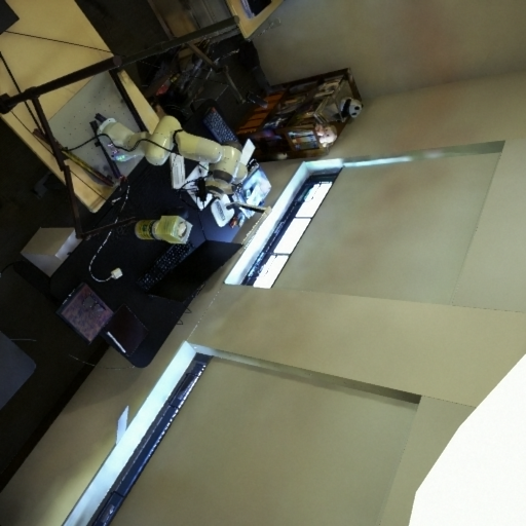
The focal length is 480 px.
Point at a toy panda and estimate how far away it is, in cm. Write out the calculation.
Pixel: (351, 109)
Opposite edges: (340, 107), (363, 105)
Size in the image = √((363 - 340)² + (107 - 105)²) = 23 px
True size ≈ 17.7 cm
Distance from the camera = focal length × true size / size in the image = 480 × 17.7 / 23 = 369.4 cm
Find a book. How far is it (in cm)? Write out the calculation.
Pixel: (90, 330)
Opposite edges: (68, 295), (101, 328)
Size in the image = √((101 - 68)² + (328 - 295)²) = 47 px
True size ≈ 24.4 cm
Distance from the camera = focal length × true size / size in the image = 480 × 24.4 / 47 = 249.2 cm
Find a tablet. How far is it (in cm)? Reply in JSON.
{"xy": [128, 334], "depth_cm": 264.7}
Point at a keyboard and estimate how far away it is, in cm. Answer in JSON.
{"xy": [218, 129], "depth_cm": 306.0}
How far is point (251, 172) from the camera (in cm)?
334.4
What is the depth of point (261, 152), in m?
4.154
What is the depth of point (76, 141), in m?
2.328
